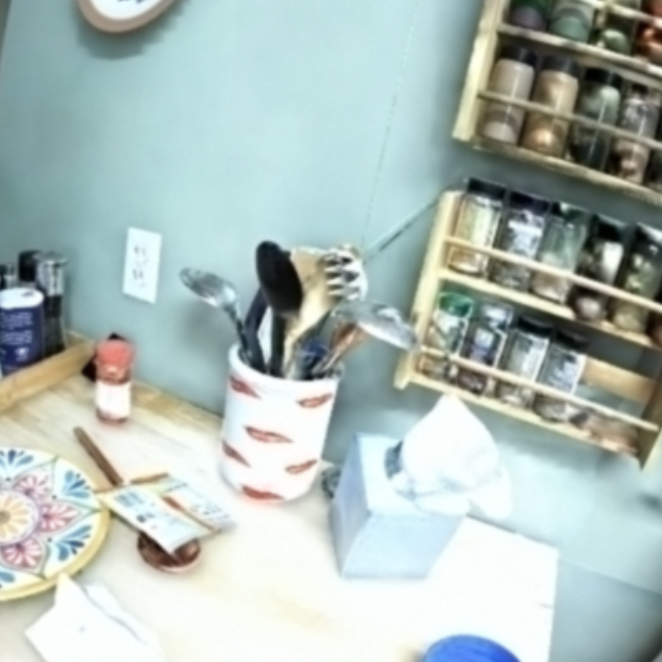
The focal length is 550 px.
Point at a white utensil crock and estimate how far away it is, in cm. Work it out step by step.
Position in the image: (283, 431)
Opposite edges: (224, 413), (327, 424)
Span in pixels = √((327 - 224)² + (424 - 413)²) = 104 px
Physical span ≈ 12.9 cm
Distance from the camera = focal length · physical span / span in pixels = 550 · 12.9 / 104 = 68.2 cm
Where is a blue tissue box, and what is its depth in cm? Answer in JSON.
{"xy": [418, 491], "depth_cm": 54.7}
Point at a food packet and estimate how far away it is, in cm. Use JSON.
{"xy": [177, 514], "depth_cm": 57.7}
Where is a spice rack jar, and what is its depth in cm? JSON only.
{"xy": [529, 220], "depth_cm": 54.7}
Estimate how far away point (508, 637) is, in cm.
55.5
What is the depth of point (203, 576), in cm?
55.3
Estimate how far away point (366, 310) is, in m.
0.514
